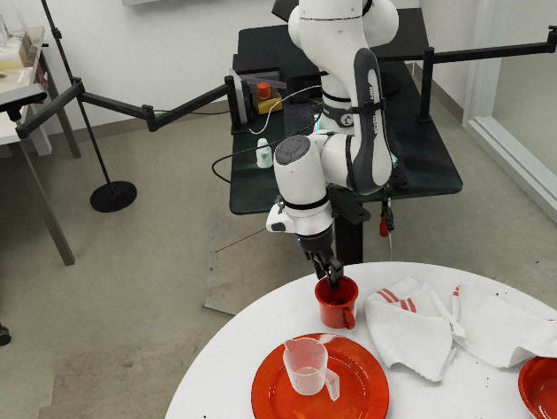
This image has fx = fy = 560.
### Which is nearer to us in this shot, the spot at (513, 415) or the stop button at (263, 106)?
The spot at (513, 415) is in front.

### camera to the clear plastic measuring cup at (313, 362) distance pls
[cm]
110 cm, roughly.

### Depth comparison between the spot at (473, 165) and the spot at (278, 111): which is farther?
The spot at (473, 165) is further away.

